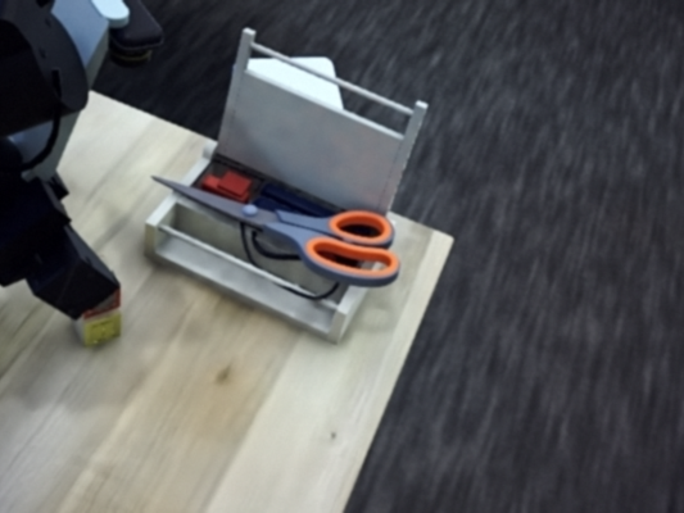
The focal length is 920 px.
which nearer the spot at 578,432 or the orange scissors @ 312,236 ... orange scissors @ 312,236
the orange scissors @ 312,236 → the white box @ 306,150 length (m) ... 0.08
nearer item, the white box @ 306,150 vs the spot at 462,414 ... white box @ 306,150
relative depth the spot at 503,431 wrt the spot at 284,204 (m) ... 0.98
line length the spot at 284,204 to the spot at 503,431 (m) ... 1.11
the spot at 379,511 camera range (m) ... 1.61
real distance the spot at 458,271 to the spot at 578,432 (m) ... 0.44
